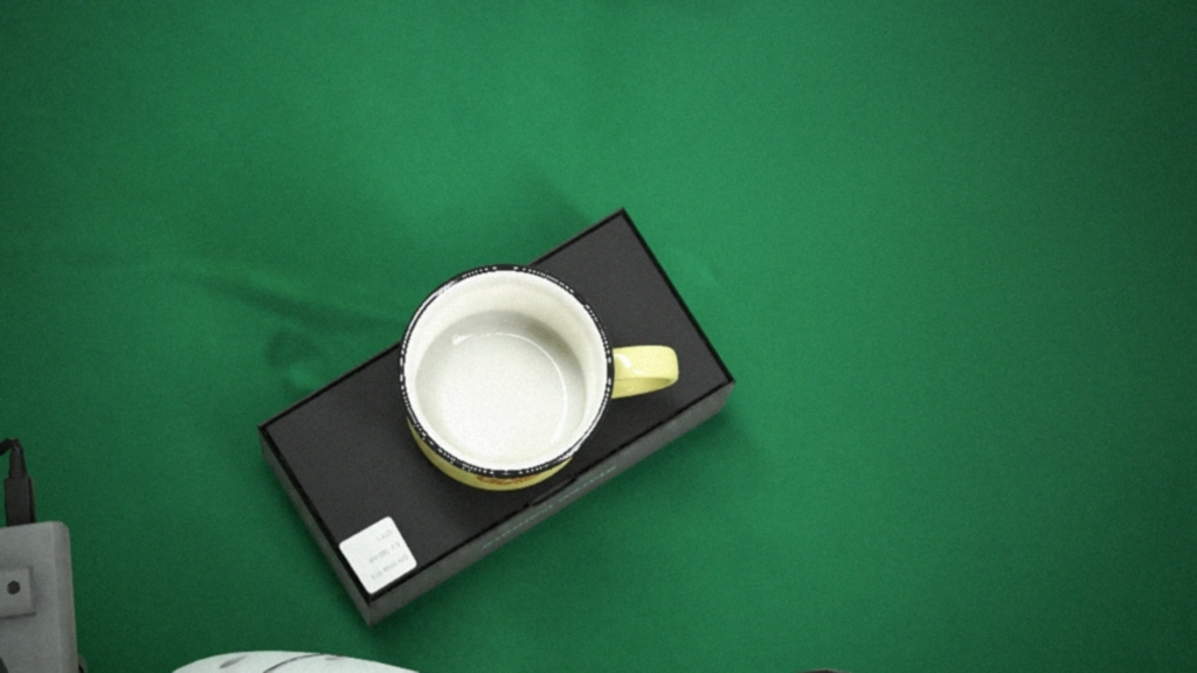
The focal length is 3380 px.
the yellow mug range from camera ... 1.56 metres
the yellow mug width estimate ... 0.10 metres
